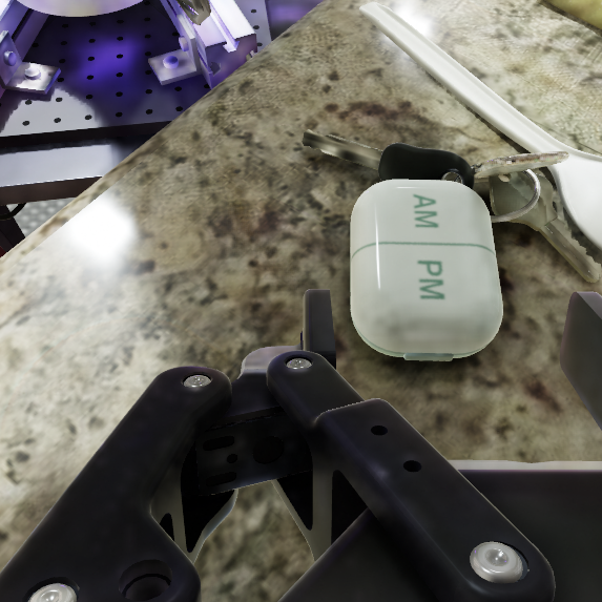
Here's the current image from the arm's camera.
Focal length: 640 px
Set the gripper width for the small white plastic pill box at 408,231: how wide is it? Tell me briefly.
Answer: About 4.3 centimeters across.
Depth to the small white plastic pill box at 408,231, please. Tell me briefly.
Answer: Estimated at 19.0 centimeters.
